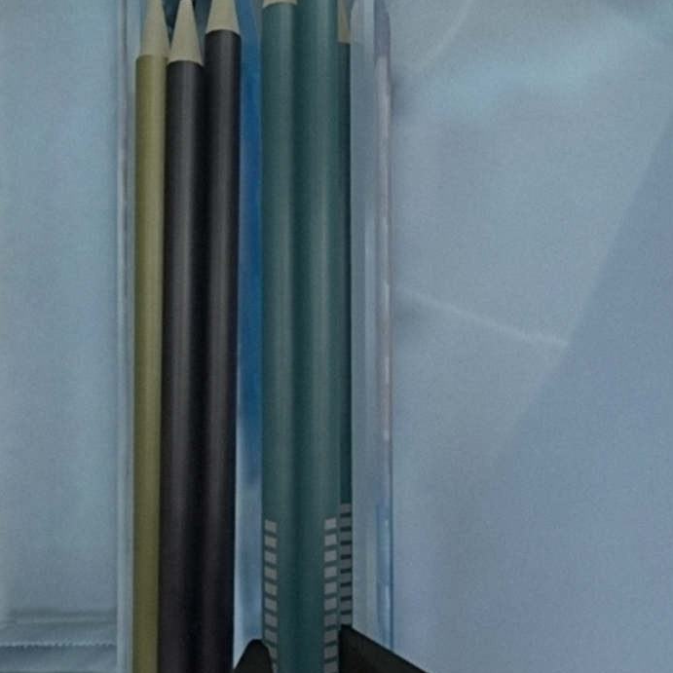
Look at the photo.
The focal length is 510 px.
Q: For the spot at (x=588, y=243) and the black pencil at (x=223, y=462), whose distance to the camera is larger?
[A] the black pencil at (x=223, y=462)
[B] the spot at (x=588, y=243)
A: B
Q: What is the distance between the spot at (x=383, y=361) and the black pencil at (x=223, y=462), measured point to point?
[A] 0.035 meters
[B] 0.022 meters
A: A
Q: What depth does the camera see the spot at (x=23, y=630) at?
[A] 0.149 meters
[B] 0.223 meters
[C] 0.100 meters
A: C
Q: Estimate how far from the lens the spot at (x=383, y=361) is.
[A] 0.151 meters
[B] 0.100 meters
A: B
